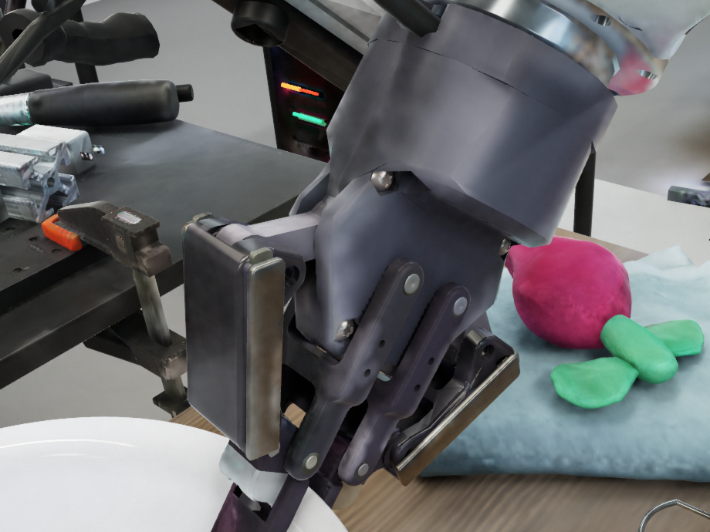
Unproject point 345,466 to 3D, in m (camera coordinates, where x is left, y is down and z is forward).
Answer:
(0.003, 0.060, 0.259)

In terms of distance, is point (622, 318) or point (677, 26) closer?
point (677, 26)

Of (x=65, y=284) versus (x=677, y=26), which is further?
(x=65, y=284)

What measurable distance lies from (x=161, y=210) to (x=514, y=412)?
29.2cm

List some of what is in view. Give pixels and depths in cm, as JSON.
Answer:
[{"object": "beetroot plushie", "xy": [585, 311], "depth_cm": 39.3}, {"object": "black cylindrical handle", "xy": [115, 96], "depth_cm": 68.0}]

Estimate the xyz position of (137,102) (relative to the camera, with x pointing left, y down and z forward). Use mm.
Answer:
(170, -129, 678)

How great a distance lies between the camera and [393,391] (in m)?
0.257

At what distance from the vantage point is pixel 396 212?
236 mm

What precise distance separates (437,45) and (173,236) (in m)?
0.338

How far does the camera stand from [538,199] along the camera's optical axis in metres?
0.233

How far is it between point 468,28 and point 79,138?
1.499 feet

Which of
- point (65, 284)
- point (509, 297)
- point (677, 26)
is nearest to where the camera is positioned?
point (677, 26)

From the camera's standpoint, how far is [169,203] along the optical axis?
574mm

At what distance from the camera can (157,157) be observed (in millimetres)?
643

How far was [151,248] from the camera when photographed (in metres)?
0.456

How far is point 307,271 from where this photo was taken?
244mm

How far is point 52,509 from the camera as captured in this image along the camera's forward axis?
29.2 cm

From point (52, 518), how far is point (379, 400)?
0.406ft
